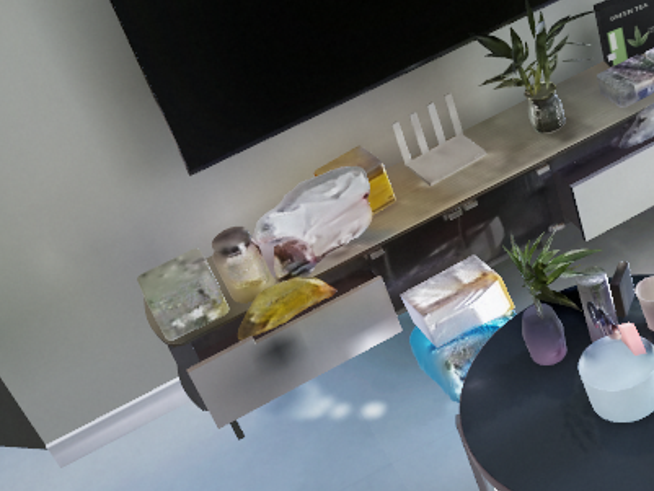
Query: Tell me if the spot at <180, 335> is nearer to the camera than 5 feet. Format: JSON
Result: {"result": false}
Query: What's the straight distance from the spot at <180, 335> over to the vase at <550, 116>? (Unit: feet) Format: JSON
Result: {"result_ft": 4.0}
Query: Is the spot at <587, 296> farther from the camera than the spot at <449, 361>, or is it the other way around? Format: JSON
Result: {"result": "spot at <449, 361>"}
